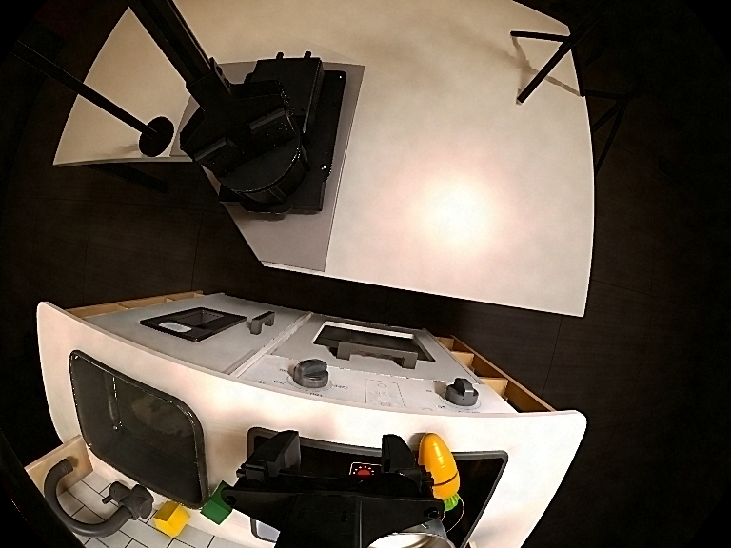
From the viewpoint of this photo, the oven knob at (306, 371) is 11.6in away.
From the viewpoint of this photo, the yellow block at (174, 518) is 8.6in away.
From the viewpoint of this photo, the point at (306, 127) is 11.7in away.
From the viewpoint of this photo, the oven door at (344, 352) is 16.2in away.
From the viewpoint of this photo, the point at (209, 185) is 30.9in away.
